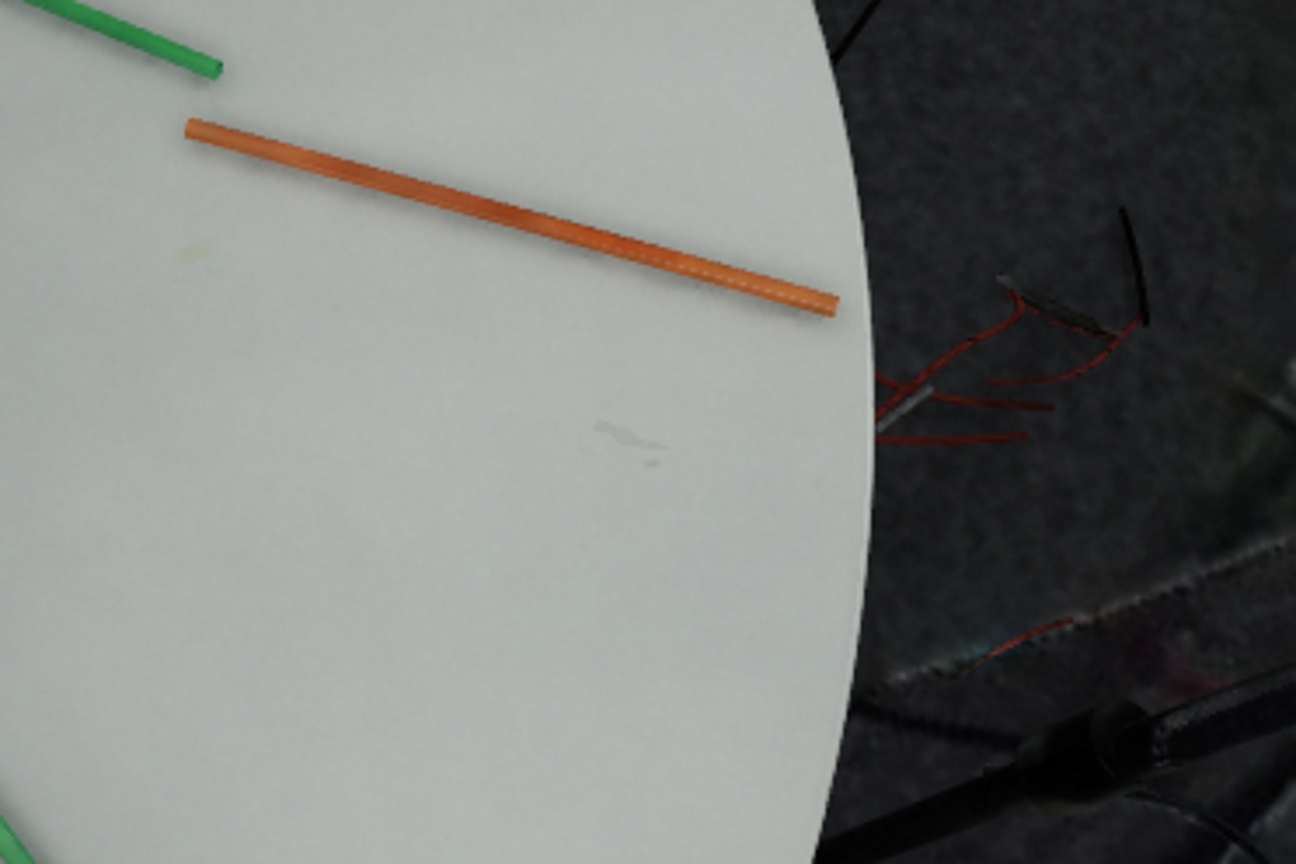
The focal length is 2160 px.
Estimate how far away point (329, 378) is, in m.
0.764
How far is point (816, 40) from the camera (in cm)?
81.3
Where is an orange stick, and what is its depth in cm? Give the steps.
Position in the image: (426, 193)
Edges: (184, 125), (836, 306)
Span in the image = √((836 − 184)² + (306 − 125)²) = 677 px
Physical span ≈ 24.6 cm
Distance from the camera = focal length × physical span / span in the image = 2160 × 24.6 / 677 = 78.5 cm
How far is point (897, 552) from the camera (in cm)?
146.8
